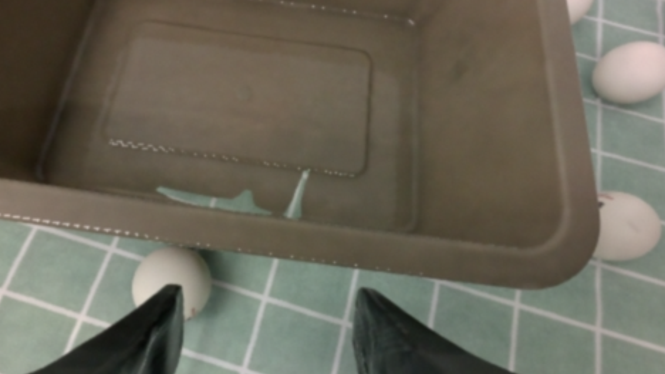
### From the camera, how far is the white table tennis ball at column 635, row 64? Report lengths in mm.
268mm

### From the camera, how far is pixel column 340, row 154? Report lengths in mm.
239mm

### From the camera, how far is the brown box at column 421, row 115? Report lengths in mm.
256mm

